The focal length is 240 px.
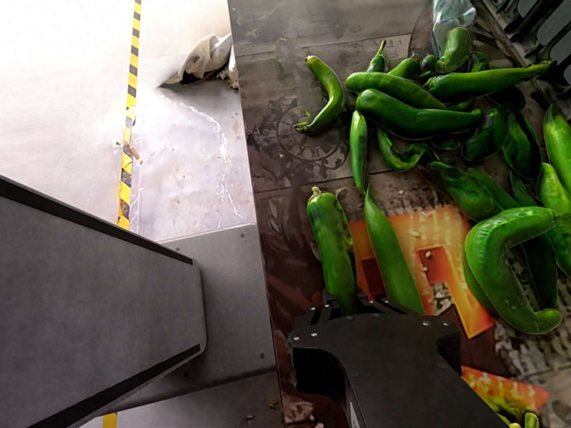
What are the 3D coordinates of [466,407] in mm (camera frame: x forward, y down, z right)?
(80, 64, 60)

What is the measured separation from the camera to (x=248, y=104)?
279 mm

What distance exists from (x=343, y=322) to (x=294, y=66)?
0.297 meters

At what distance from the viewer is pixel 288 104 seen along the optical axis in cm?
27.9

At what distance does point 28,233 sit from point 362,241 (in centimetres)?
30.5

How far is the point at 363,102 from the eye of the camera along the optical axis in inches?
9.95

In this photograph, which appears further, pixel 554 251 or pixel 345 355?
pixel 554 251

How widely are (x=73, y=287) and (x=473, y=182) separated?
0.409 m

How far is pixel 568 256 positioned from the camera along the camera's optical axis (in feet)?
0.665

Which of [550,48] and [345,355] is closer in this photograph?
[345,355]

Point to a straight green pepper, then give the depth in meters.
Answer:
(322, 222), 0.197 meters

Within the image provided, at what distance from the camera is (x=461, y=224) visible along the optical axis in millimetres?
228

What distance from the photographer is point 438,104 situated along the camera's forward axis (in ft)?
0.802

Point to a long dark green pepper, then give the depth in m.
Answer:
(544, 252), 0.202 m

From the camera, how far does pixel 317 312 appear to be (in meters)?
0.166

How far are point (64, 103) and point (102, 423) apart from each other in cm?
143.2

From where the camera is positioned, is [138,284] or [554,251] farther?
[138,284]

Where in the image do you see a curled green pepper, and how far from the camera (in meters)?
(495, 240), 0.199 meters

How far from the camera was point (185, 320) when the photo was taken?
49.9 centimetres

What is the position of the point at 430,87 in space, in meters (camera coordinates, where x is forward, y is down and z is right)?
(0.266, -0.141, 0.161)
